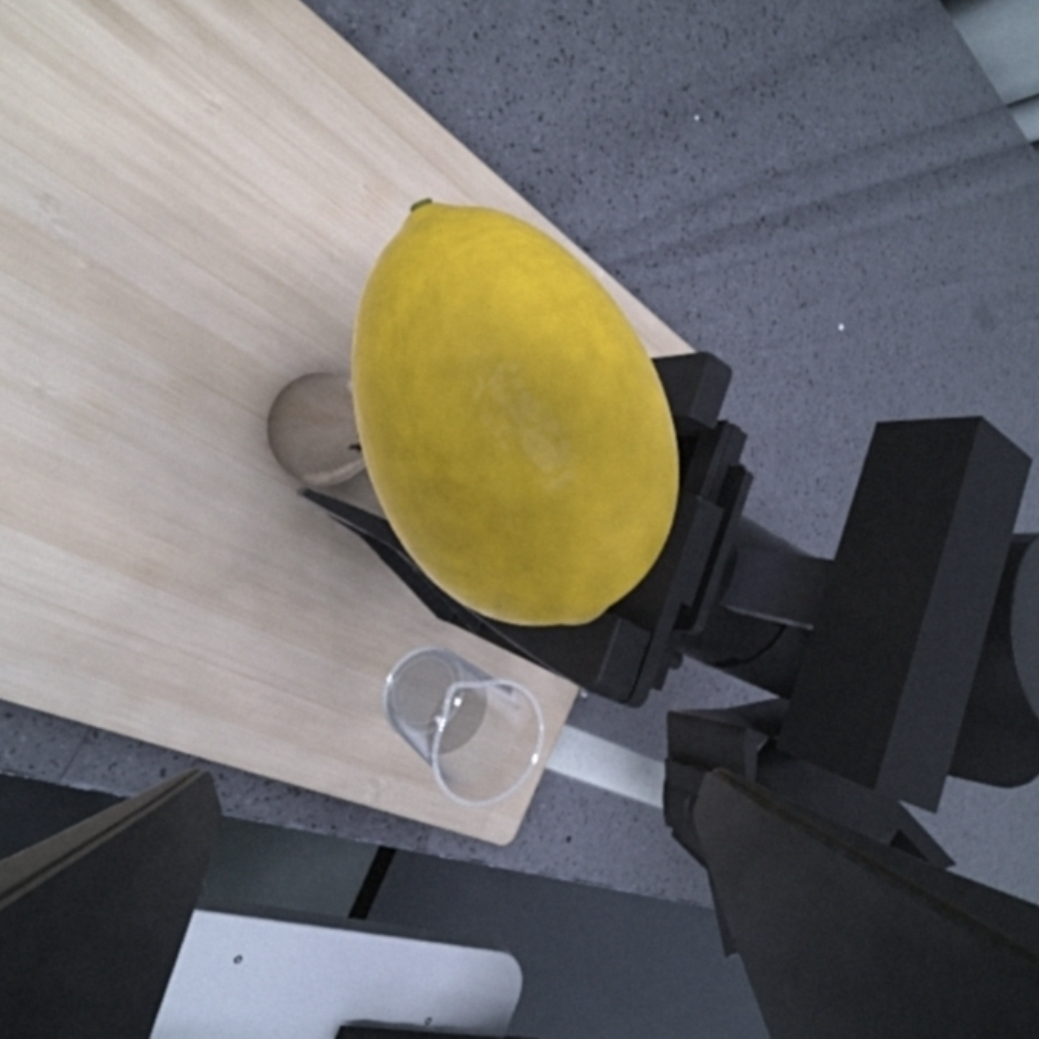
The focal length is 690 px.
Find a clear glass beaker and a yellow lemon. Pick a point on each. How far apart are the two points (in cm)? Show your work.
Clear glass beaker: pixel (491, 729), depth ≈ 29.4 cm
Yellow lemon: pixel (492, 382), depth ≈ 11.9 cm
Gap across the image ≈ 12.2 cm
Depth gap = 29.4 - 11.9 = 17.5 cm
Total distance = sqrt(gap across the image^2 + depth gap^2) = sqrt(12.2^2 + 17.5^2) = 21.3 cm
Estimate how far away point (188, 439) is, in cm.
25.6
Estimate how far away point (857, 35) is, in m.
0.442
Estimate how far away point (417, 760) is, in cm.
31.4
